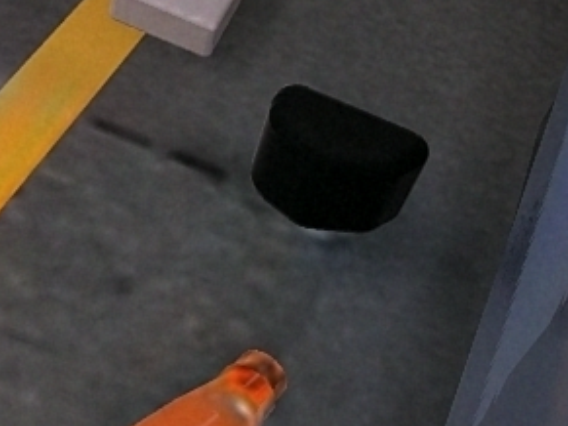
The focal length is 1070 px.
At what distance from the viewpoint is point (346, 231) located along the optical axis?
2.099ft

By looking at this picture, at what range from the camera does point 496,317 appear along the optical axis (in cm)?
41.3

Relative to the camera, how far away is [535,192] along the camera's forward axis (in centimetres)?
46.6

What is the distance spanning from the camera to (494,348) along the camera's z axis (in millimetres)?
385

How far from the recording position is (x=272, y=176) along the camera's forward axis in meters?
0.623
